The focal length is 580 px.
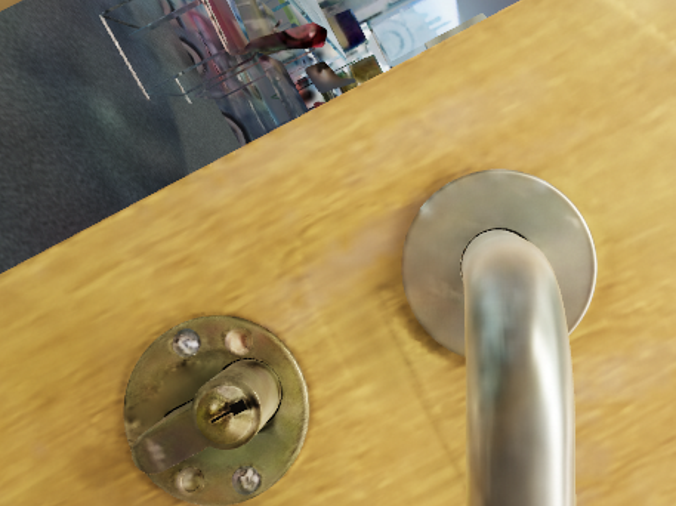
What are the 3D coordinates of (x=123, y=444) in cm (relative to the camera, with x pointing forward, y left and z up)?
(17.0, 5.2, -4.7)

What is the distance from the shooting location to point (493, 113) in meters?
0.14

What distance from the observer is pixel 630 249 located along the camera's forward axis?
13.8 cm

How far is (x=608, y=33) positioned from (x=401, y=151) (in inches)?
2.46

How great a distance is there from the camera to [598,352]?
0.14 metres

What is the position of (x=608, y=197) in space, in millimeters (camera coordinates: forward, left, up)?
(138, -71, 15)

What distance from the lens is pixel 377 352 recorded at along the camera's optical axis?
154 millimetres

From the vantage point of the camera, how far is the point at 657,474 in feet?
0.47

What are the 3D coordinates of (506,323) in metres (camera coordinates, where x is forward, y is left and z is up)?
(0.095, -0.029, -0.011)

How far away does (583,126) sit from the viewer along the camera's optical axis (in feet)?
0.45

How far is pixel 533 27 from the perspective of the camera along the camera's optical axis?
137 mm

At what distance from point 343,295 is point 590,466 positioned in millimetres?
77

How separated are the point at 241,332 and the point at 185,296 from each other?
0.059ft

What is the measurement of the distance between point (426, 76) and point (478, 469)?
95 mm

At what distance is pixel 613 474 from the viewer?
144mm

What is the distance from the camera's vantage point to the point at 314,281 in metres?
0.16
